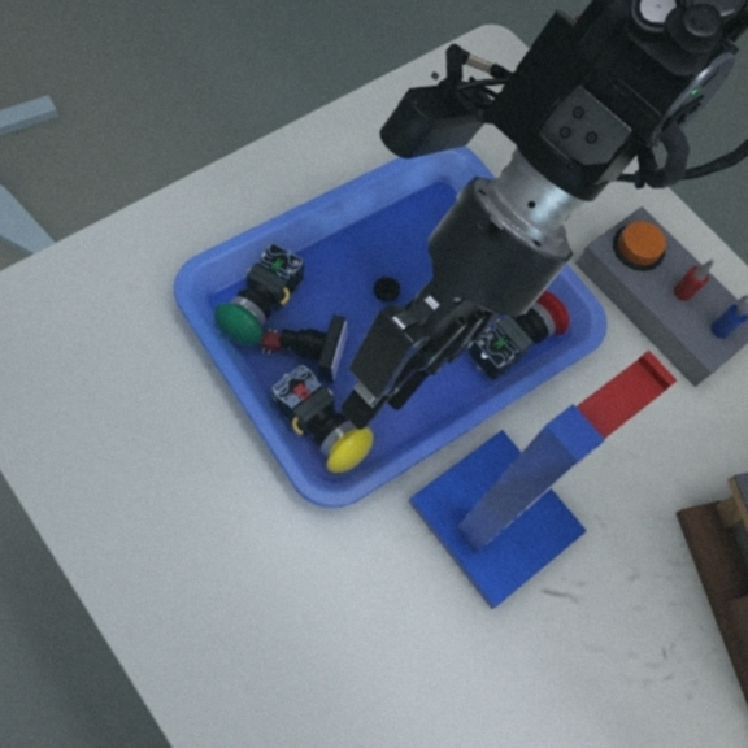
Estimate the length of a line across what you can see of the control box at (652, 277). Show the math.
Actual size ≈ 14.3 cm
Edges: (607, 230), (730, 357)
Size in pixels = √((730 − 607)² + (357 − 230)²) = 177 px
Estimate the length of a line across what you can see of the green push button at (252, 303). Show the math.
Actual size ≈ 8.5 cm
Edges: (228, 337), (290, 251)
Size in pixels = √((290 − 228)² + (337 − 251)²) = 106 px
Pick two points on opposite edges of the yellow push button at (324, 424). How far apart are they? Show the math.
Actual size ≈ 8.3 cm
Edges: (280, 380), (360, 460)
Size in pixels = √((360 − 280)² + (460 − 380)²) = 113 px
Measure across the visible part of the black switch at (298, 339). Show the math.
Actual size ≈ 5.9 cm
Edges: (268, 330), (342, 352)
Size in pixels = √((342 − 268)² + (352 − 330)²) = 77 px
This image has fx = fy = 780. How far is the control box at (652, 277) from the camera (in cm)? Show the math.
Depth = focal length × actual size / size in pixels = 780 × 14.3 / 177 = 63.0 cm
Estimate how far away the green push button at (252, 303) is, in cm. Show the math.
Depth = focal length × actual size / size in pixels = 780 × 8.5 / 106 = 62.5 cm
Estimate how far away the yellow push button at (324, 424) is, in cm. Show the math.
Depth = focal length × actual size / size in pixels = 780 × 8.3 / 113 = 57.3 cm
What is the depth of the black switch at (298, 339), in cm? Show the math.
Depth = focal length × actual size / size in pixels = 780 × 5.9 / 77 = 59.8 cm
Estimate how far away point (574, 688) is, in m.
0.539
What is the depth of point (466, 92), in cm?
45.6
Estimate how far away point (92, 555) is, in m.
0.538
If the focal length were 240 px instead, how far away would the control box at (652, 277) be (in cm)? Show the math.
Depth = focal length × actual size / size in pixels = 240 × 14.3 / 177 = 19.4 cm
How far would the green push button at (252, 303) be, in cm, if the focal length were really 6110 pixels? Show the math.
Depth = focal length × actual size / size in pixels = 6110 × 8.5 / 106 = 490.0 cm
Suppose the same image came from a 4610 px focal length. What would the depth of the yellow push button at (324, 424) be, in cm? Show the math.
Depth = focal length × actual size / size in pixels = 4610 × 8.3 / 113 = 338.6 cm
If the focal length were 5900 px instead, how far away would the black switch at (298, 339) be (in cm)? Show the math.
Depth = focal length × actual size / size in pixels = 5900 × 5.9 / 77 = 452.1 cm
